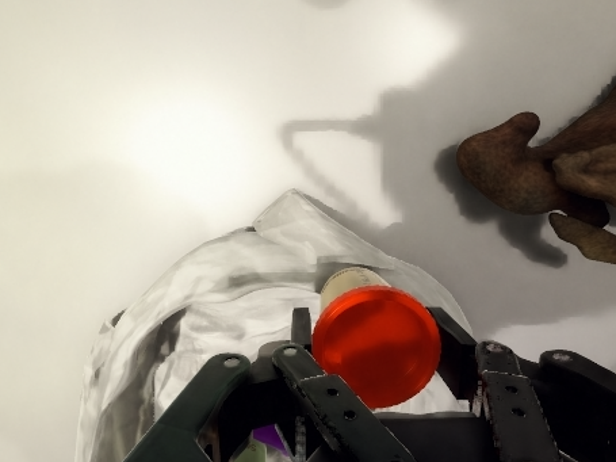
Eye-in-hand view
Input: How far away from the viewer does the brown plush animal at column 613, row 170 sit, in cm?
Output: roughly 20.7 cm
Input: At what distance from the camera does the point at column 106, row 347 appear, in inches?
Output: roughly 10.0 in
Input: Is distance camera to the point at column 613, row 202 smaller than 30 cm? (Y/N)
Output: Y
